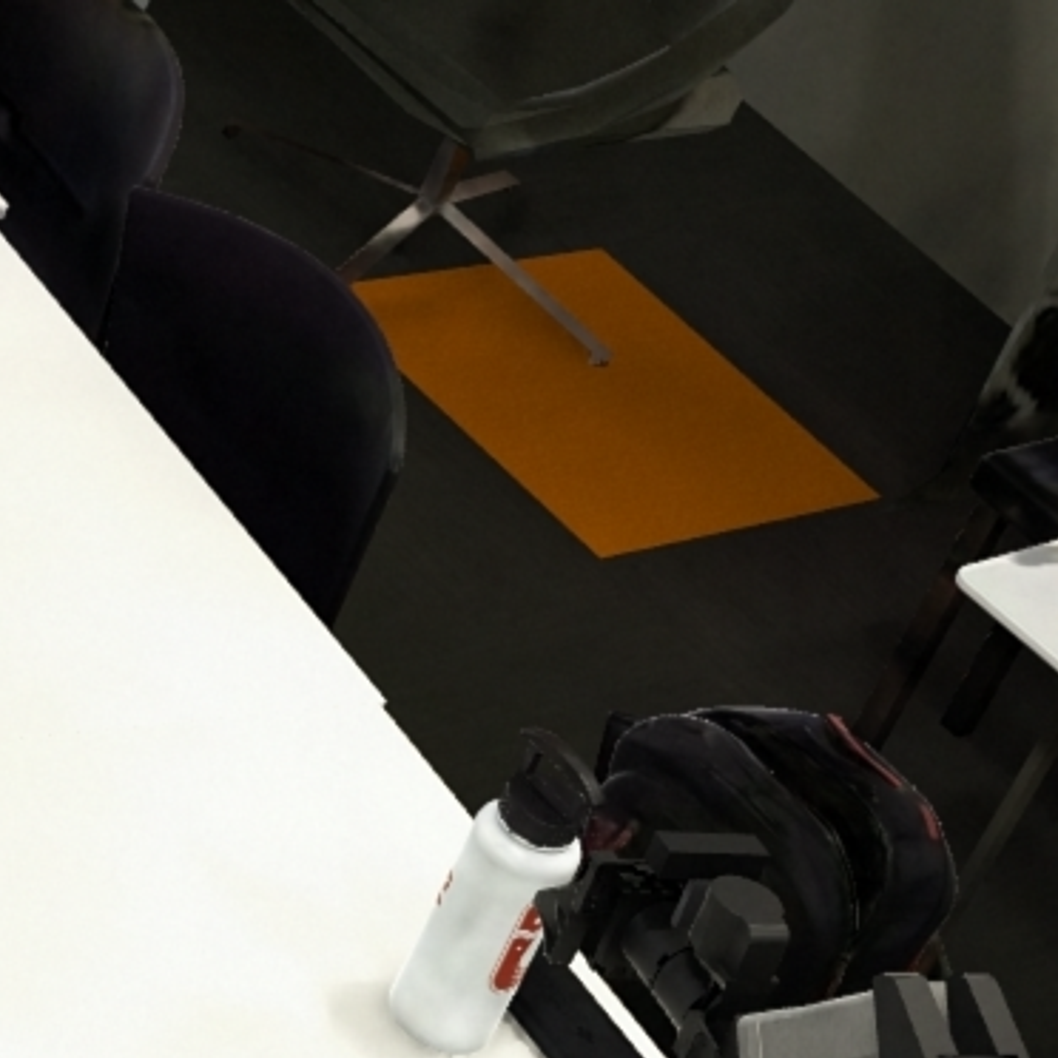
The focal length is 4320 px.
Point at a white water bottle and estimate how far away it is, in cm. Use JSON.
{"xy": [428, 1005], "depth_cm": 347.5}
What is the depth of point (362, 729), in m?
3.811
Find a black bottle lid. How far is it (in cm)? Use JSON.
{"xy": [524, 794], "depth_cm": 339.1}
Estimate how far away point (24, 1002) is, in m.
3.345
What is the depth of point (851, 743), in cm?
370.5
